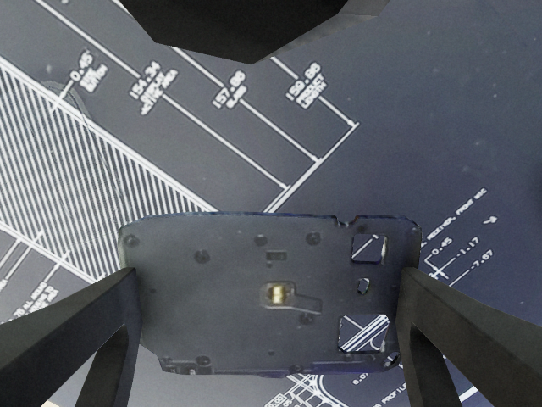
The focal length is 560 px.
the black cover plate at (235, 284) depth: 13.0 cm
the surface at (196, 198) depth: 16.1 cm
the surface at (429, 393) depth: 11.3 cm
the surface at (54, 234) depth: 16.8 cm
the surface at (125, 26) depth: 13.8 cm
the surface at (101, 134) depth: 15.2 cm
